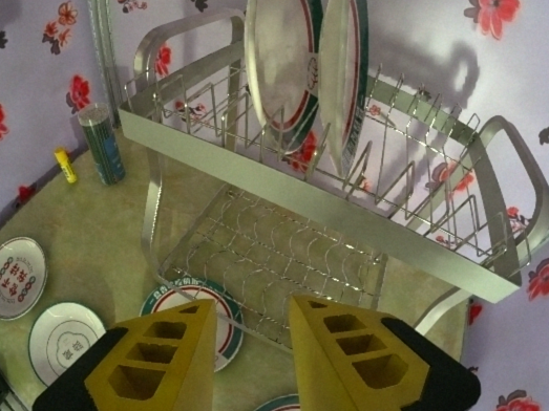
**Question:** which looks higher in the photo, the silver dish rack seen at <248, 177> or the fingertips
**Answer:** the silver dish rack seen at <248, 177>

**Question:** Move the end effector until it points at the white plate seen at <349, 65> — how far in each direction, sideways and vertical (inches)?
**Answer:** right by 4.5 / up by 4.4

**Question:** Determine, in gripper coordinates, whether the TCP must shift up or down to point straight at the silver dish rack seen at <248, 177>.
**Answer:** up

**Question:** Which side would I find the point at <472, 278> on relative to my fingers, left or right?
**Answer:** right

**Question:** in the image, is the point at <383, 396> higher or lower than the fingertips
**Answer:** lower

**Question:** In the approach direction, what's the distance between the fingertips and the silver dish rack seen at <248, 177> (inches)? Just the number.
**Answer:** 4.0

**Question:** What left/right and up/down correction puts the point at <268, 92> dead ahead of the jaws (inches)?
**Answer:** right by 0.7 / up by 2.9

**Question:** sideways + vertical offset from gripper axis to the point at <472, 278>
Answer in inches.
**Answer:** right by 6.3 / down by 1.2

